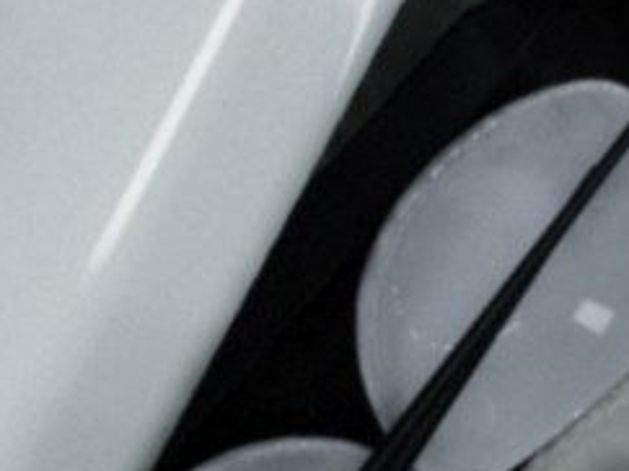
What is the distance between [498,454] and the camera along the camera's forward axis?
313 millimetres

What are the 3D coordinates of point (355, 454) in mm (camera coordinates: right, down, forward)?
(12, 63, 276)

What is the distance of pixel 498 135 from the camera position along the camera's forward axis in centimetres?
28.1

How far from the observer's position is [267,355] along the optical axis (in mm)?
286

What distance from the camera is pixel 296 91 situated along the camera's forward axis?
0.085 meters

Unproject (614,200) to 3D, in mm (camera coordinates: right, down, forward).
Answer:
(103, -13, 316)

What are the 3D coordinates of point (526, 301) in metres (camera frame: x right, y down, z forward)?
(0.076, 0.022, 0.332)

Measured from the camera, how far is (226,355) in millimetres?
240

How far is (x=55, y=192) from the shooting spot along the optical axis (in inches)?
3.50

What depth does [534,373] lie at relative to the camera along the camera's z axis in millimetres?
330

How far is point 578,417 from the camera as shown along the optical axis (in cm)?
33.8

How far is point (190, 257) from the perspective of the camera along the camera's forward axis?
86 millimetres
